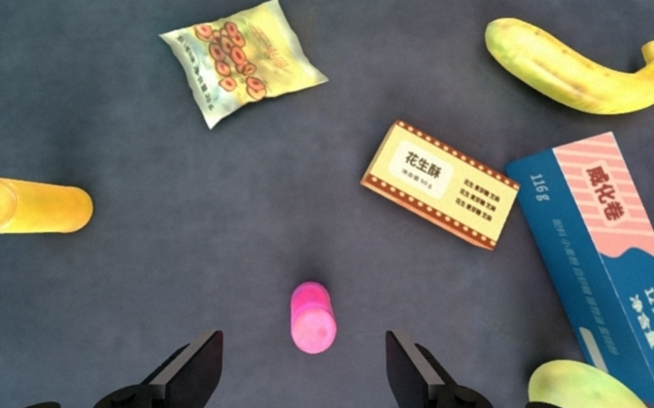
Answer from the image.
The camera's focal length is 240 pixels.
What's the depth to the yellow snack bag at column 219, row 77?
19.3 centimetres
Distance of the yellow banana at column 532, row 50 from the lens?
21.3 centimetres
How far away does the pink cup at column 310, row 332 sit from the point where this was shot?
14.9 centimetres
